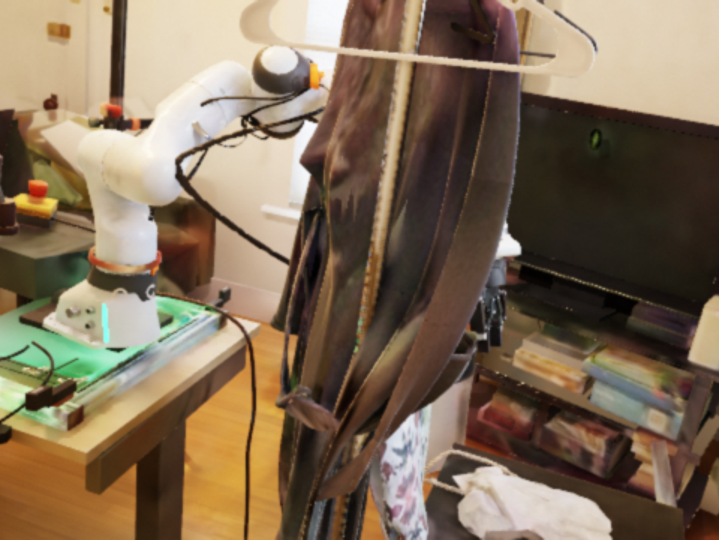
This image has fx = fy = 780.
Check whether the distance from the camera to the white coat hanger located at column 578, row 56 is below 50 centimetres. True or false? False.
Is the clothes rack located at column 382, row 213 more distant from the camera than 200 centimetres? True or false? False.
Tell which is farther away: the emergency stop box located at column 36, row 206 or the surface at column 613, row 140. surface at column 613, row 140
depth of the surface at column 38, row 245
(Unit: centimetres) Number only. 167
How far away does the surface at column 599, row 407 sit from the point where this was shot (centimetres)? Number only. 261
